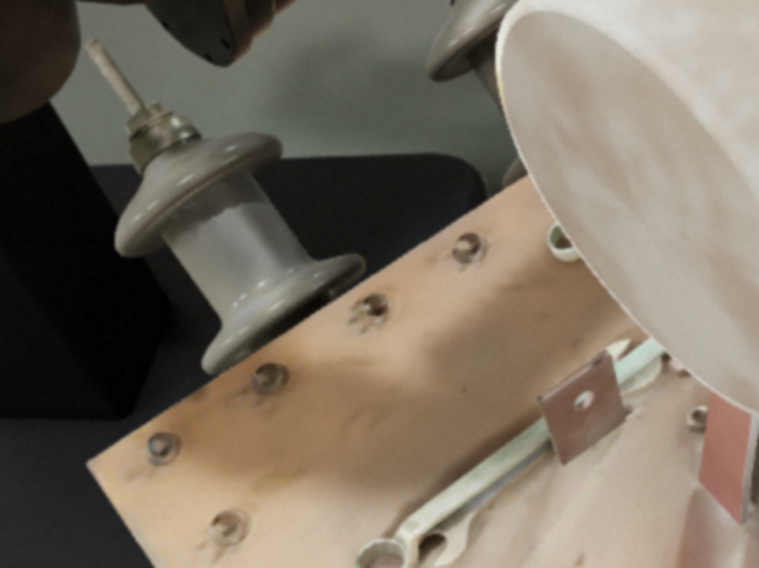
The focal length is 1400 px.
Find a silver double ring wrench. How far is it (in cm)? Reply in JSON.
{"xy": [417, 521], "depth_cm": 73.8}
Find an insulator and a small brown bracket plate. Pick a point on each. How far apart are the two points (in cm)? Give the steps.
Insulator: pixel (270, 266), depth: about 92.2 cm
Small brown bracket plate: pixel (584, 416), depth: about 74.9 cm
Offset across the image: about 21.6 cm
Depth offset = 92.2 - 74.9 = 17.3 cm
Distance = sqrt(offset across the image^2 + depth offset^2) = sqrt(21.6^2 + 17.3^2) = 27.7 cm
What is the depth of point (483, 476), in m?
0.751
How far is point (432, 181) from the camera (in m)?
1.464
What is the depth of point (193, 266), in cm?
93.2
